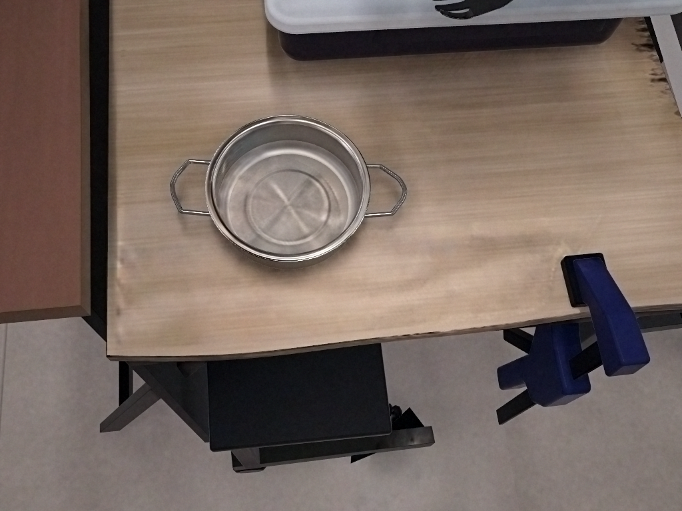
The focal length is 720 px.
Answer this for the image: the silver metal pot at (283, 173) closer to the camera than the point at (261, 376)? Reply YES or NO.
YES
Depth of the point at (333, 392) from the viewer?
about 805 mm
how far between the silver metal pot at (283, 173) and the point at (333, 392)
about 390 mm
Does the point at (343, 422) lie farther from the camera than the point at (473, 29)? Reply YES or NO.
YES
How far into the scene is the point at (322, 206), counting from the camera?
about 468 mm
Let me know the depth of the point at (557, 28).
about 489 mm
